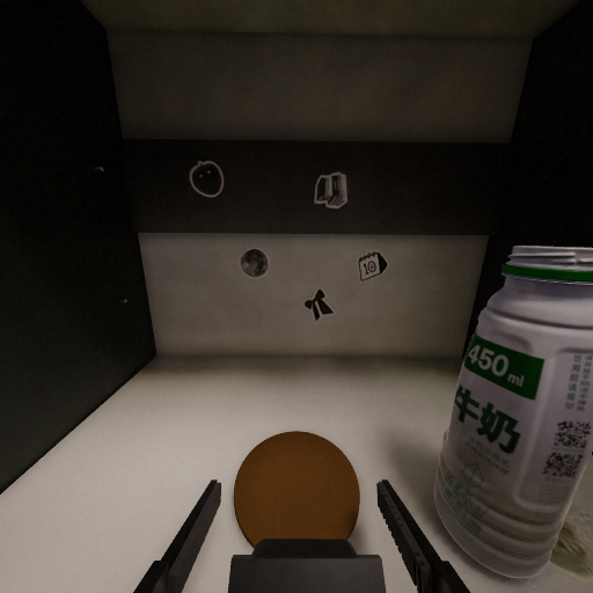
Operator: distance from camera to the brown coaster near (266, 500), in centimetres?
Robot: 17.2 cm
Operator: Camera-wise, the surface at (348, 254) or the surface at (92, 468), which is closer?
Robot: the surface at (92, 468)
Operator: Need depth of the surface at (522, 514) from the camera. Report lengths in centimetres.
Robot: 12.3 cm
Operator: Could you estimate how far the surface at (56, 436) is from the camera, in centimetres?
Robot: 22.3 cm
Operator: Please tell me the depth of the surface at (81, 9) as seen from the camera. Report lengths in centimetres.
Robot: 24.4 cm
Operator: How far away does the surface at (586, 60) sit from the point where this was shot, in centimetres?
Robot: 22.8 cm
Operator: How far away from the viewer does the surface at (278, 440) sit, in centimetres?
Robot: 22.2 cm
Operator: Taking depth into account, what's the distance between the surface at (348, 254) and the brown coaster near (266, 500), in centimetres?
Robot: 28.9 cm
